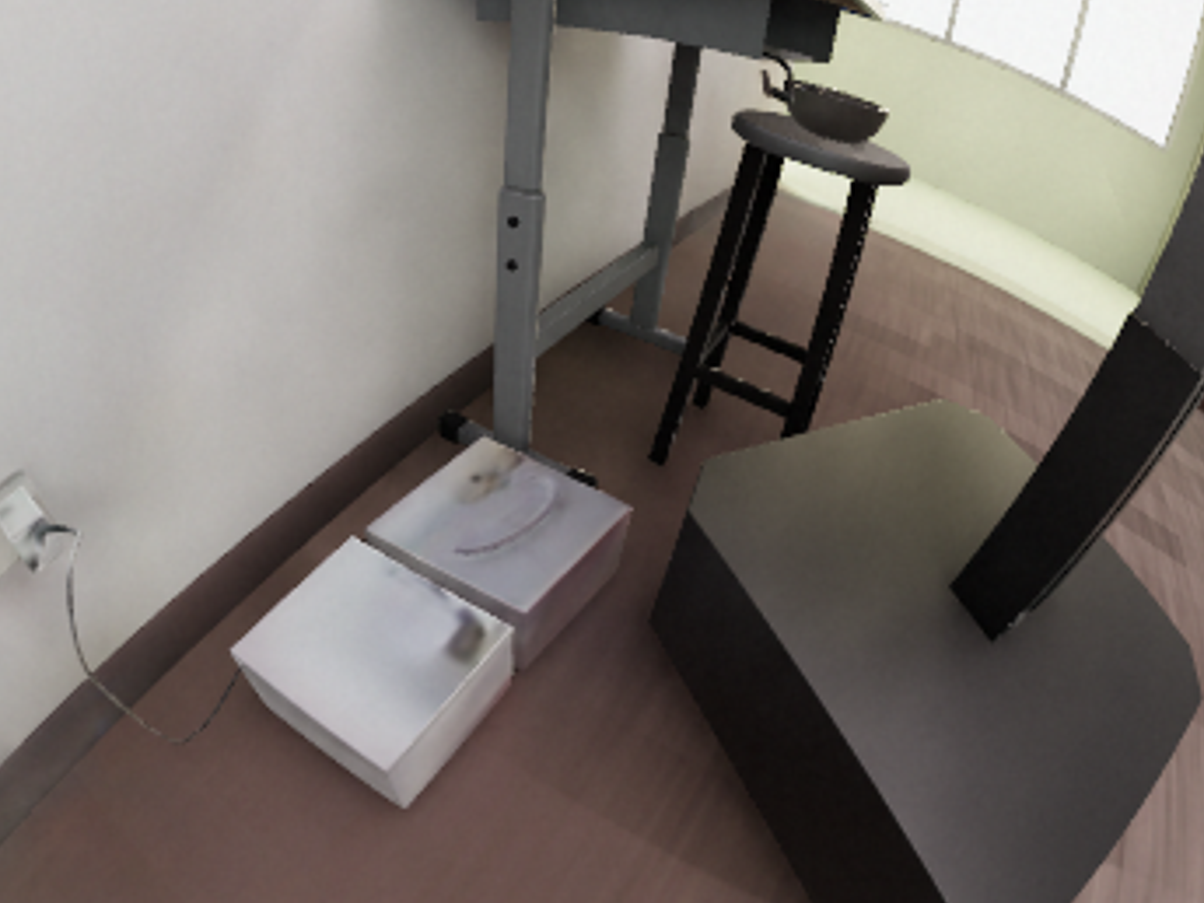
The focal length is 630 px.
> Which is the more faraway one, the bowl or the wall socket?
The bowl is the more distant one.
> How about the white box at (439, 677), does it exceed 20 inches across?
no
